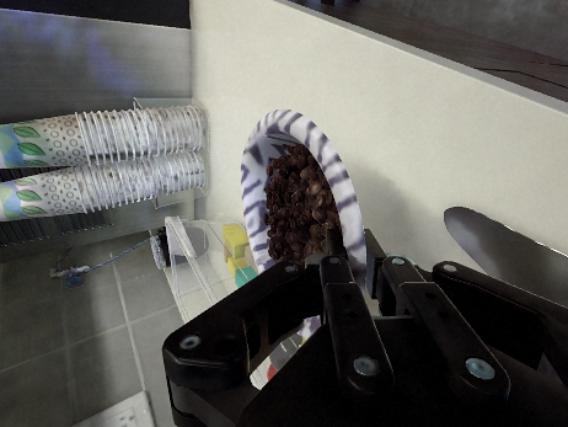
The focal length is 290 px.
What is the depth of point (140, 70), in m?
0.52
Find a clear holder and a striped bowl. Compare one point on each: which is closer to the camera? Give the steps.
Clear holder: at (177, 143), depth ~ 54.0 cm
Striped bowl: at (287, 128), depth ~ 16.7 cm
Compare the depths: 16.7 < 54.0
Closer to the camera: striped bowl
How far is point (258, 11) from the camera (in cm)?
34.2
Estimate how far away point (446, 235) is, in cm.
21.0
